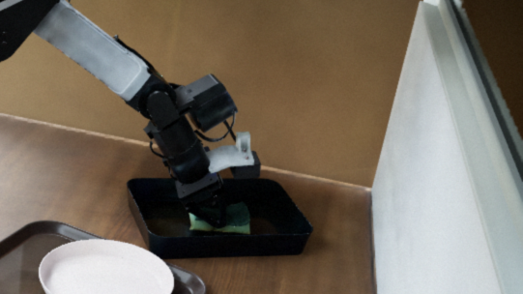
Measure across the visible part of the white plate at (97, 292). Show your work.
True span ≈ 18.2 cm
Edges: (40, 281), (174, 281)
Span in pixels = 174 − 40 = 134 px
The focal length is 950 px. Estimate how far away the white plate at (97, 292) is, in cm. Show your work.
Distance = focal length × true span / span in pixels = 950 × 18.2 / 134 = 129.0 cm
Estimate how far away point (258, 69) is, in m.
1.691
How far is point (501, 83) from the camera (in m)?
1.071
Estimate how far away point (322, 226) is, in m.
1.587
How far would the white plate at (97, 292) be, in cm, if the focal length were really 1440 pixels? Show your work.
Distance = focal length × true span / span in pixels = 1440 × 18.2 / 134 = 195.6 cm
